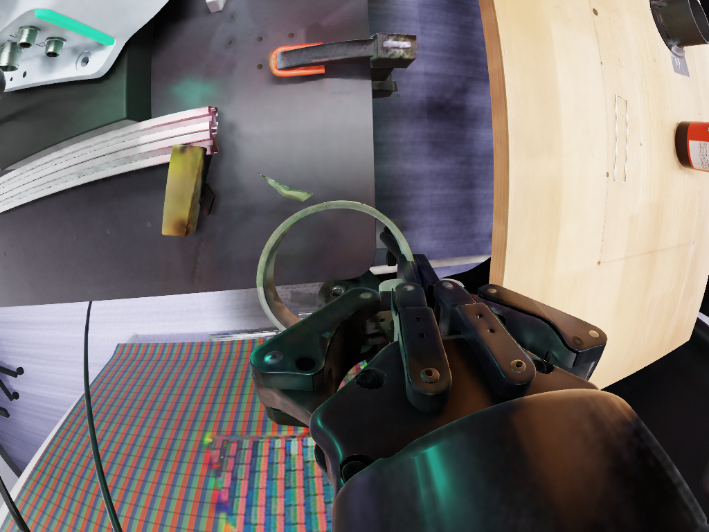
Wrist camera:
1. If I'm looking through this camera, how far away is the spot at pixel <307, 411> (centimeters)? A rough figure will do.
8
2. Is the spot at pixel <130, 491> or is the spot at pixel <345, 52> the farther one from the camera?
spot at pixel <130, 491>
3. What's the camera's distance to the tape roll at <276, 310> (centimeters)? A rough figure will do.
17
